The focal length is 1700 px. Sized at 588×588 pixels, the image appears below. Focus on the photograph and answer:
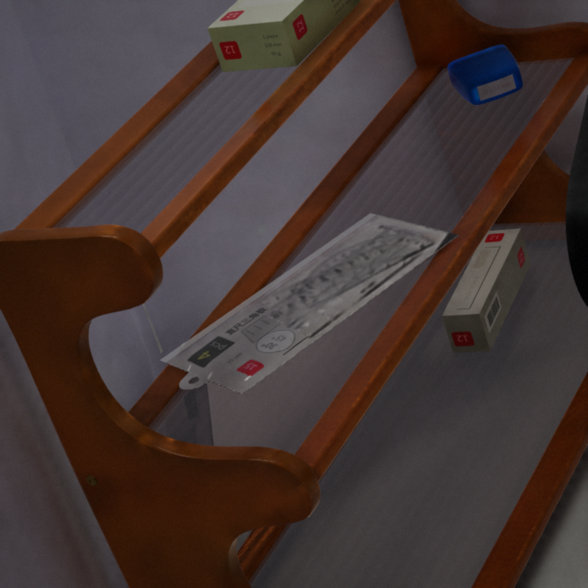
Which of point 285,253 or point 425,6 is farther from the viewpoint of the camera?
point 425,6

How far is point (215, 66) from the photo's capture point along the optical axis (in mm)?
1003

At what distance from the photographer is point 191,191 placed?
854 millimetres

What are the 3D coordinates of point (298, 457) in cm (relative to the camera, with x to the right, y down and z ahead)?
(0.2, 8.1, 84.7)

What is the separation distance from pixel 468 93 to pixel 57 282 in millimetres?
427

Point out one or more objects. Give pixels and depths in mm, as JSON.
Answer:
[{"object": "clear plastic package", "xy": [334, 279], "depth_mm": 1006}, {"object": "grey small box", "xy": [480, 305], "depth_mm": 1148}]

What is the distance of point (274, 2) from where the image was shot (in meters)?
0.98

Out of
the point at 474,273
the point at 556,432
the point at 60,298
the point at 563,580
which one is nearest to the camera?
the point at 60,298

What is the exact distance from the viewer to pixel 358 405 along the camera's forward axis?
0.89m

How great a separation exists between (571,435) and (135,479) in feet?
0.95

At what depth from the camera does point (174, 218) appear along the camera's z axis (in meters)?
0.83

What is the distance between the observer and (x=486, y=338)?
1.15 m

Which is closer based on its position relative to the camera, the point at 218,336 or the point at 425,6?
the point at 218,336

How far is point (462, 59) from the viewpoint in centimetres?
119.7

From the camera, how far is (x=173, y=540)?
91.4cm

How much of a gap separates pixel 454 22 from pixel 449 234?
0.856 ft

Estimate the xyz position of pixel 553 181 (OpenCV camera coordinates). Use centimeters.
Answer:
(19.3, -8.4, 126.0)

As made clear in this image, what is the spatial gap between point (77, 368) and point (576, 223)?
428mm
